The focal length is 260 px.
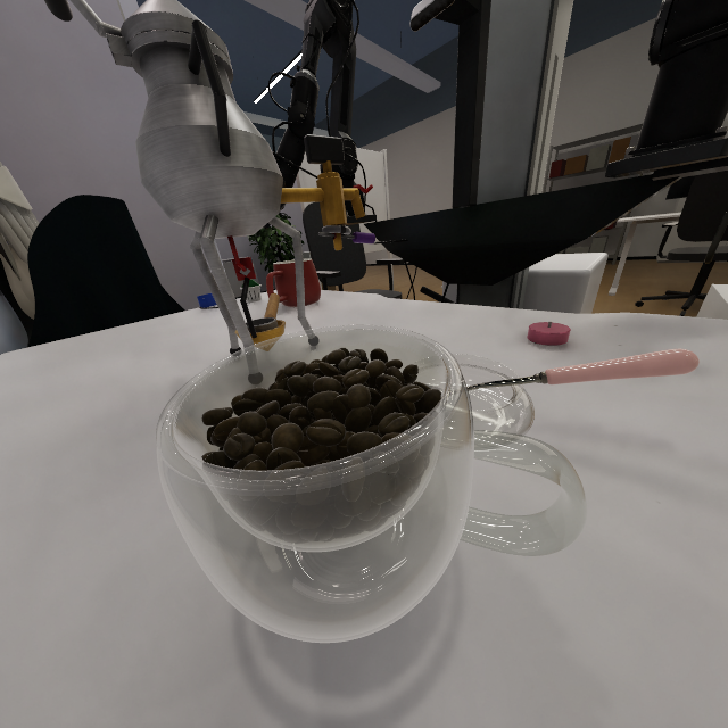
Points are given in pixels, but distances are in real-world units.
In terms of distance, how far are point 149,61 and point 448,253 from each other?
2.019ft

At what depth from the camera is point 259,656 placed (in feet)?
0.27

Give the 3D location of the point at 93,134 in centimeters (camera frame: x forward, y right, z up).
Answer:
(107.6, -113.1, 96.0)

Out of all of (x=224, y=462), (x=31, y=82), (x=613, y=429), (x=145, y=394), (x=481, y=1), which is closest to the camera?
(x=224, y=462)

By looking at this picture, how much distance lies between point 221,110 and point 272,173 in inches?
2.09

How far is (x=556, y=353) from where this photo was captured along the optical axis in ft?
0.80

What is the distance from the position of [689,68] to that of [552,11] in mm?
382

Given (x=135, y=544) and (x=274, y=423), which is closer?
(x=274, y=423)

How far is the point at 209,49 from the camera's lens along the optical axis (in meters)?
0.15

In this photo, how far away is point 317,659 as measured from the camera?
0.268 ft

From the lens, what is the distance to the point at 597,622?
0.08 metres

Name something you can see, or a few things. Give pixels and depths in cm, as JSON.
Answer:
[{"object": "candle", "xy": [554, 332], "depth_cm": 25.3}, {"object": "silver metal pot", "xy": [187, 91], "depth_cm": 17.8}, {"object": "pink spoon", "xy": [614, 370], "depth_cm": 13.3}, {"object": "bean", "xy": [290, 436], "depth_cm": 6.5}, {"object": "clear coffee cup", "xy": [396, 521], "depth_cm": 5.0}]

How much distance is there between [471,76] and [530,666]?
74.3 cm

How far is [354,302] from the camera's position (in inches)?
21.18

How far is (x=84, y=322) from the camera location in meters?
0.70

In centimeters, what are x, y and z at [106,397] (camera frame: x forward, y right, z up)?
(26.4, -26.4, -3.4)

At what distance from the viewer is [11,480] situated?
0.17m
